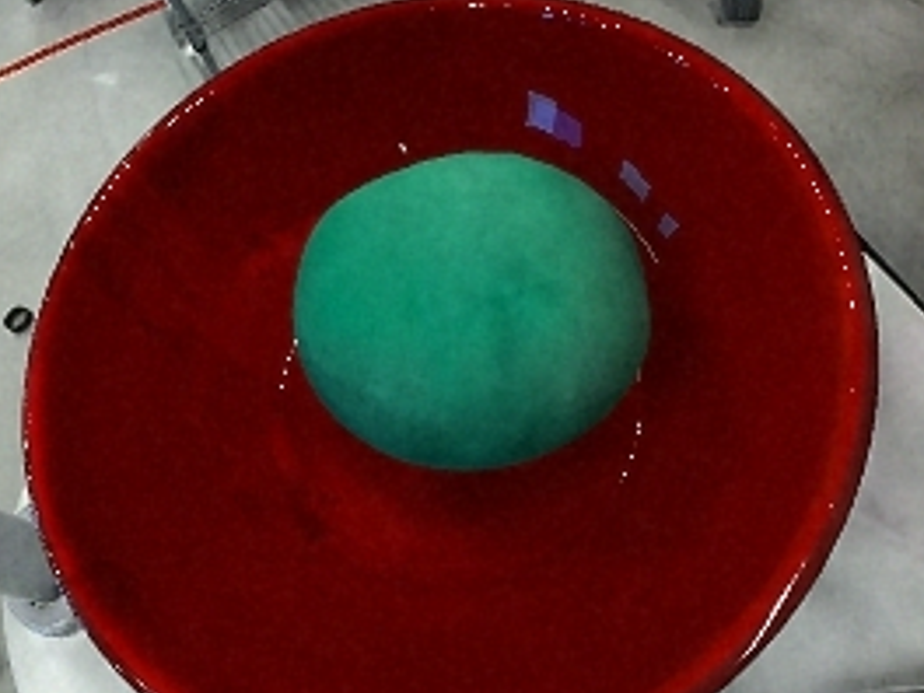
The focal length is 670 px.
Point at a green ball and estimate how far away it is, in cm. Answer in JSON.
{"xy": [495, 372], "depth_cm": 10.1}
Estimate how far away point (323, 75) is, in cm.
15.4
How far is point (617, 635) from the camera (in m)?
0.10
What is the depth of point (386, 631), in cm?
11.4
